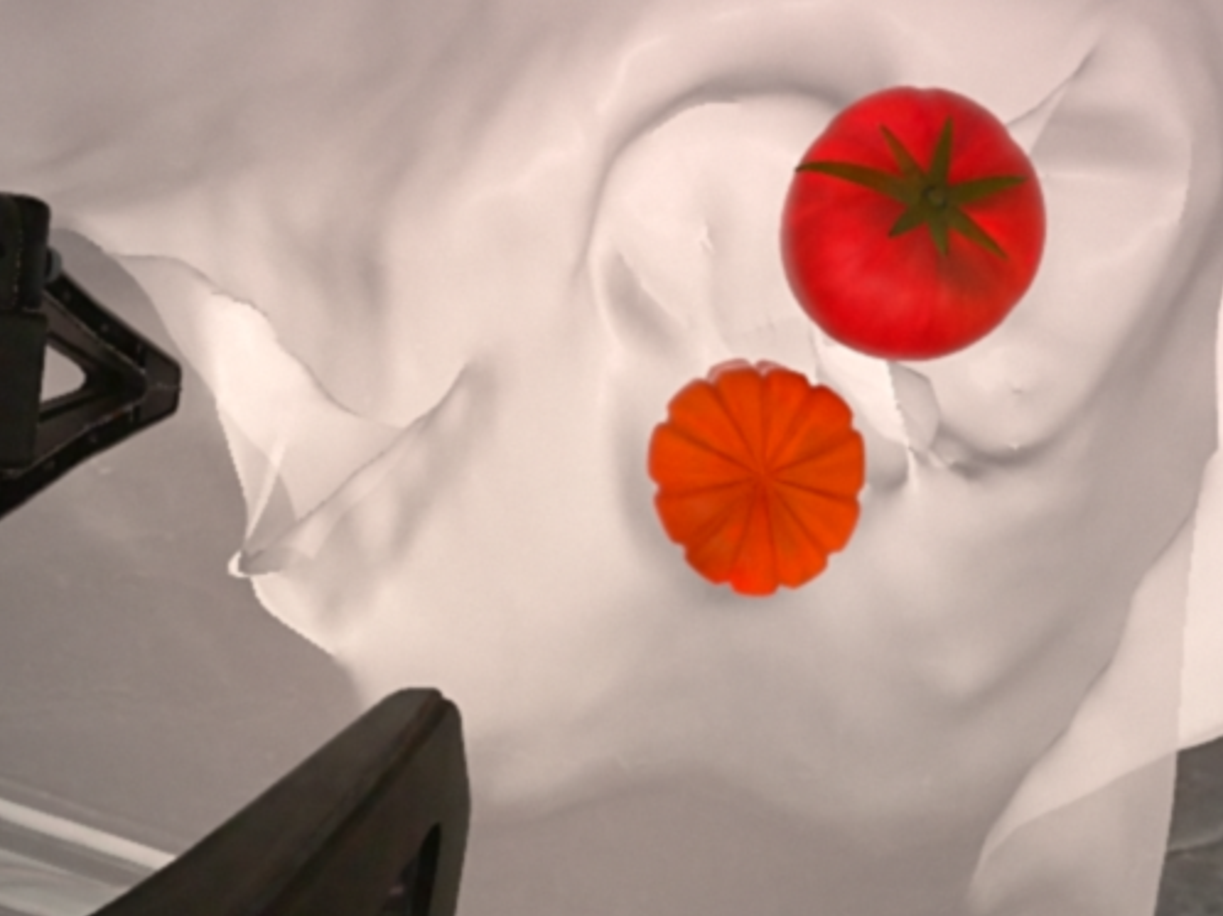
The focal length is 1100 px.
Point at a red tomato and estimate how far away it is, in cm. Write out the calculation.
Pixel: (934, 170)
Opposite edges: (822, 328), (1002, 123)
Size in pixels = √((1002 − 822)² + (328 − 123)²) = 273 px
Real size ≈ 7.7 cm
Depth = focal length × real size / size in pixels = 1100 × 7.7 / 273 = 31.0 cm
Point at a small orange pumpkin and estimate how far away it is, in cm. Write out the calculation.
Pixel: (752, 458)
Opposite edges: (704, 578), (805, 376)
Size in pixels = √((805 − 704)² + (578 − 376)²) = 226 px
Real size ≈ 6.6 cm
Depth = focal length × real size / size in pixels = 1100 × 6.6 / 226 = 32.1 cm
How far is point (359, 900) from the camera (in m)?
0.076
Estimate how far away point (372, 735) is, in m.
0.088
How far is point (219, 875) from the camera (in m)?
0.067
